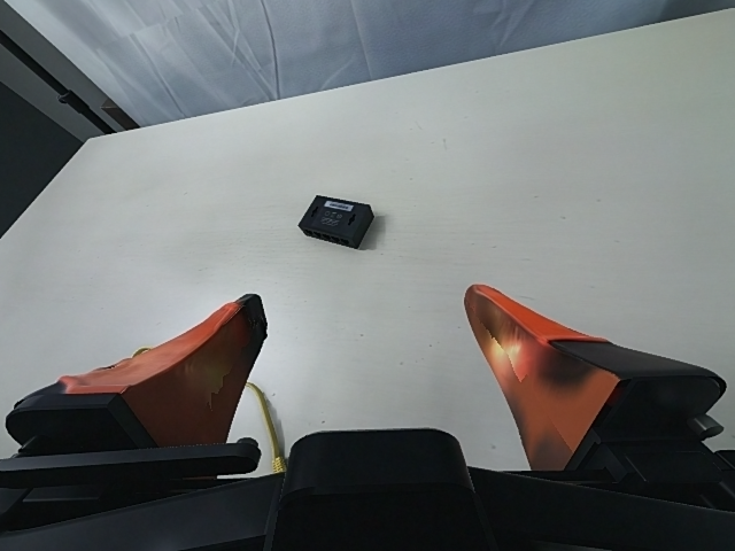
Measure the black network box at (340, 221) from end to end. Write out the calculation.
Real size ≈ 8.5 cm
Endpoints: (306, 212), (367, 228)
Size in pixels = √((367 − 306)² + (228 − 212)²) = 63 px
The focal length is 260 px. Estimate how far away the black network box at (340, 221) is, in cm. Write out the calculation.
Depth = focal length × real size ÷ size in pixels = 260 × 8.5 ÷ 63 = 35.1 cm
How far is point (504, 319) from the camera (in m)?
0.098
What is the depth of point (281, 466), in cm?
23.2
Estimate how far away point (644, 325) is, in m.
0.215
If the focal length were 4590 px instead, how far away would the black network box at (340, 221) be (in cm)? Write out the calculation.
Depth = focal length × real size ÷ size in pixels = 4590 × 8.5 ÷ 63 = 619.3 cm
